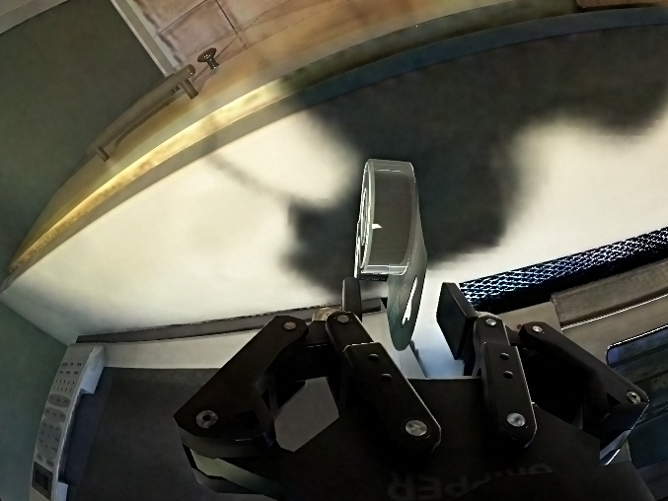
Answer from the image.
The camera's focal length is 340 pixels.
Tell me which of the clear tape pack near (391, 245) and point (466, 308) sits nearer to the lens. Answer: point (466, 308)
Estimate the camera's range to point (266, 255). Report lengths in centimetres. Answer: 26.8
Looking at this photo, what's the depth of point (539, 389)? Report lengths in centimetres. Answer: 11.1
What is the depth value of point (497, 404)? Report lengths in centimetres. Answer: 7.2
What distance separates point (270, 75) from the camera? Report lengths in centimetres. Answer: 21.5
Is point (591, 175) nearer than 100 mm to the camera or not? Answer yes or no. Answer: No
